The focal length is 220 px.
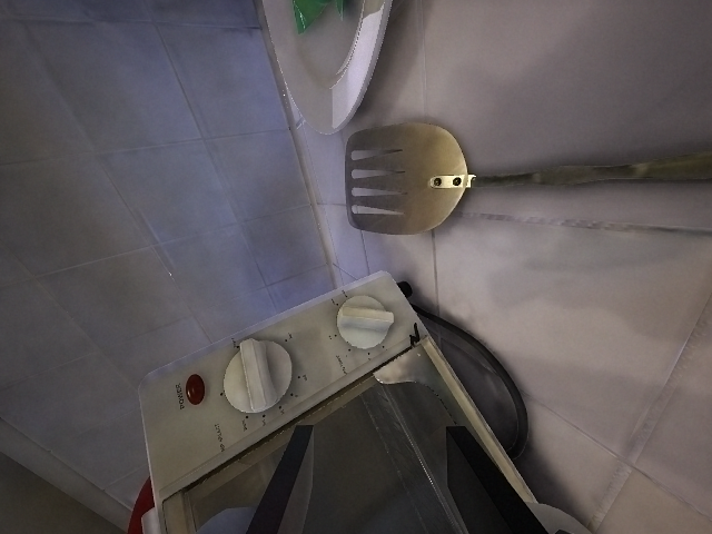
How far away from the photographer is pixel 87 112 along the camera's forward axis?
232 mm

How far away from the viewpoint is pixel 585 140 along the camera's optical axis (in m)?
0.078

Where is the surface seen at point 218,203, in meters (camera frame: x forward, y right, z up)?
(0.308, -0.195, 0.091)

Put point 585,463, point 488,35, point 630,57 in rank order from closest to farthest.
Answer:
point 630,57 → point 488,35 → point 585,463

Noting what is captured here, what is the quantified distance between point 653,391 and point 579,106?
113mm

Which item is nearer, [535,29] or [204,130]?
[535,29]

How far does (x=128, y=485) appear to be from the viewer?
35.6 cm

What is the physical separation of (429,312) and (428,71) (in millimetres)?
169

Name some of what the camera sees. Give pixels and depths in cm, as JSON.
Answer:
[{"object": "spatula", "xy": [428, 181], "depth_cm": 13.1}]

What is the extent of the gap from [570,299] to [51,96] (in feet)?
1.510

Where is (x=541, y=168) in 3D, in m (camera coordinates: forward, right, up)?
(0.091, 0.078, 0.041)

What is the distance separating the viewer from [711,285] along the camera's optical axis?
0.066 metres

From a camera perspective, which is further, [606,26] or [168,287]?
[168,287]

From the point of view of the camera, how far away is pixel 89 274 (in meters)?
0.266

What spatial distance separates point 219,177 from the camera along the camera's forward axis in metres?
0.301

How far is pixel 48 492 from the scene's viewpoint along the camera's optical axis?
300mm

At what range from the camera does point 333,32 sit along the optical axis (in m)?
0.162

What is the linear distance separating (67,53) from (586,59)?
41.6cm
